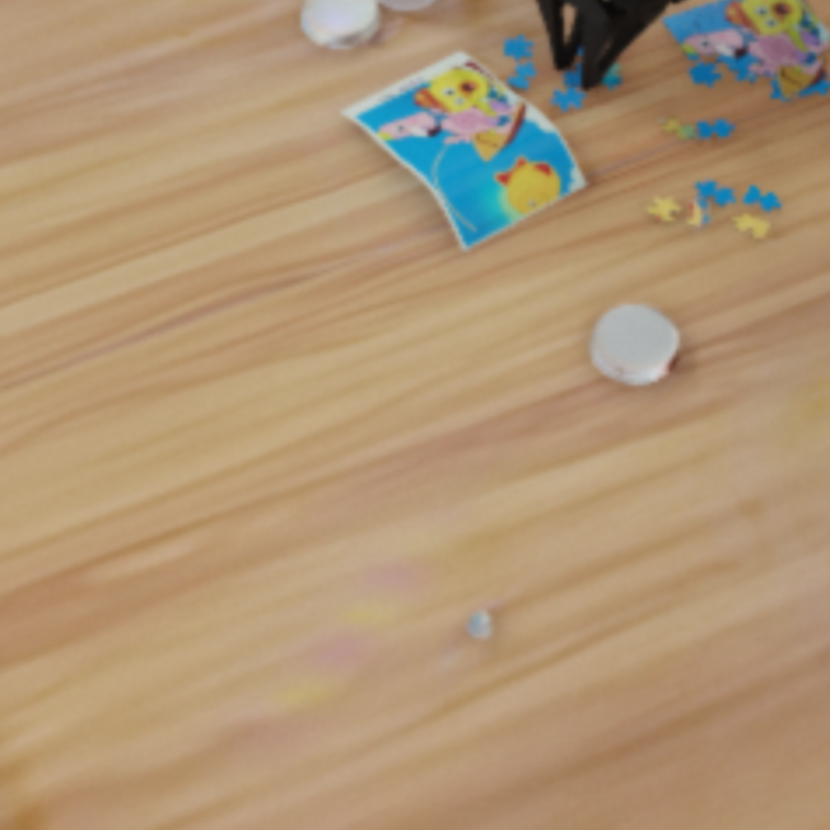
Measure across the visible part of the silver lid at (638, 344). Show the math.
Actual size ~ 5.7 cm
Opposite edges: (589, 344), (679, 344)
Apparent size = 679 - 589 = 90 px
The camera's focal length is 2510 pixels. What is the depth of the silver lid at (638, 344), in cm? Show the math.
Distance = focal length * actual size / apparent size = 2510 * 5.7 / 90 = 159.0 cm
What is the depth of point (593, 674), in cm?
146.9
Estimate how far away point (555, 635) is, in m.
1.486
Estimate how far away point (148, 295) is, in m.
1.656
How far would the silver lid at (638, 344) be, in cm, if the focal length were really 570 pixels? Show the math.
Distance = focal length * actual size / apparent size = 570 * 5.7 / 90 = 36.1 cm
